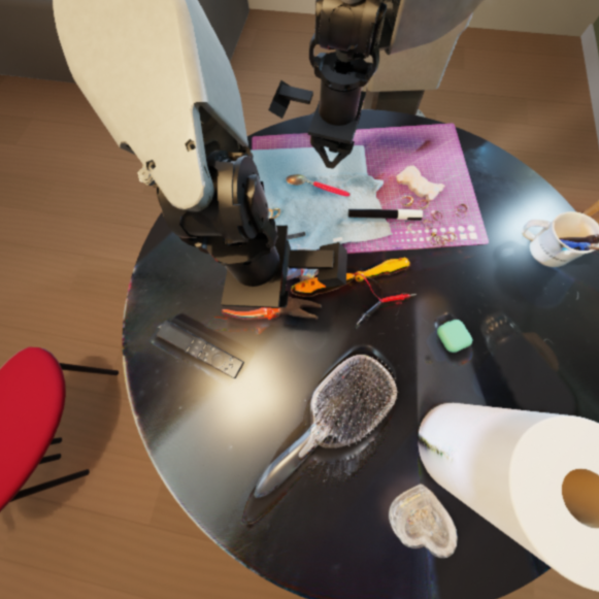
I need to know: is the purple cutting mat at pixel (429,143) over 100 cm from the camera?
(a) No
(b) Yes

a

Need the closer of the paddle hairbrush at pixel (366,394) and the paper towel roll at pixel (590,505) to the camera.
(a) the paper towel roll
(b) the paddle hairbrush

a

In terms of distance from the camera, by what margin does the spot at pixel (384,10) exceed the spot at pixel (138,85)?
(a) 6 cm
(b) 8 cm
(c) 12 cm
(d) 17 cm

c

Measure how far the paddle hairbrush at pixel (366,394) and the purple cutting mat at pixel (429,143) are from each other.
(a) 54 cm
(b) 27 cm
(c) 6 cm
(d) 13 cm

a

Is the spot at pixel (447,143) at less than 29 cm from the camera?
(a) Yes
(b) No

b

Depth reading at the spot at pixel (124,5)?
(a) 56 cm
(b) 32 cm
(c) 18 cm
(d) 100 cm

c

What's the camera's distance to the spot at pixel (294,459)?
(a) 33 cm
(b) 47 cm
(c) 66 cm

b

